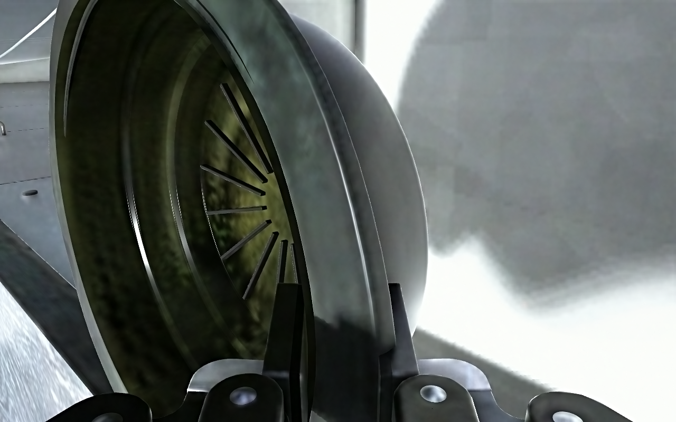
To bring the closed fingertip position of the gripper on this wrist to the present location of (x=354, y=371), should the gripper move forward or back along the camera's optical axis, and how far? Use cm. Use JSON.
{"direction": "back", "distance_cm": 2.7}

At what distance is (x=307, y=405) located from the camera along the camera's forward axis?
11.4 centimetres

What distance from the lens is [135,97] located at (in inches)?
8.40

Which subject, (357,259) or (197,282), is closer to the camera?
(357,259)

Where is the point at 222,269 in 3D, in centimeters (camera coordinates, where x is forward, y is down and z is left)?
(24.1, 2.6, 5.1)

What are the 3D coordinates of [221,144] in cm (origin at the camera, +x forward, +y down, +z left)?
(22.3, -2.7, 4.8)

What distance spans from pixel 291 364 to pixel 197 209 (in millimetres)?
161

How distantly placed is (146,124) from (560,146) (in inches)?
7.55

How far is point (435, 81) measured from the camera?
12.21 inches

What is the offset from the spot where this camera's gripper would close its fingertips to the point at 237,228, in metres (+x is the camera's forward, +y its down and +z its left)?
(0.100, -0.018, 0.042)

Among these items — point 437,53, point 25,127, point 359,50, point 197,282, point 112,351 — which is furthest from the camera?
point 25,127

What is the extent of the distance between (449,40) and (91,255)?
0.691 feet

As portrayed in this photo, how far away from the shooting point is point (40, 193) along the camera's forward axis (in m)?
0.683

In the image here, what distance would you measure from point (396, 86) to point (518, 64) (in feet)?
0.267

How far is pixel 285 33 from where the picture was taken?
9.7 centimetres

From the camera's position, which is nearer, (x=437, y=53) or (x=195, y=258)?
(x=195, y=258)

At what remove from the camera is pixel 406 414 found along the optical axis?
0.078 m

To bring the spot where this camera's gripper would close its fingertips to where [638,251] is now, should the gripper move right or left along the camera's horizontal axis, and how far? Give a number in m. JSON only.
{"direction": "right", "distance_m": 0.137}

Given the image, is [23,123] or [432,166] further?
[23,123]

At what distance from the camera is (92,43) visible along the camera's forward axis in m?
0.186

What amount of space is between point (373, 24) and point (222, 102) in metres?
0.156

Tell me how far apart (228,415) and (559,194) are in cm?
23.4

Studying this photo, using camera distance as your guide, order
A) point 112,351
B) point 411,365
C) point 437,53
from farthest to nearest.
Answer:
point 437,53 > point 112,351 > point 411,365

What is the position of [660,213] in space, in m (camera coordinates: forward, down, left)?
(0.239, 0.001, -0.141)

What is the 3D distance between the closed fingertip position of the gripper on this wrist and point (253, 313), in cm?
11.0

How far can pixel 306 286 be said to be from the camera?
0.108 m

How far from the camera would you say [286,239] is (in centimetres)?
20.7
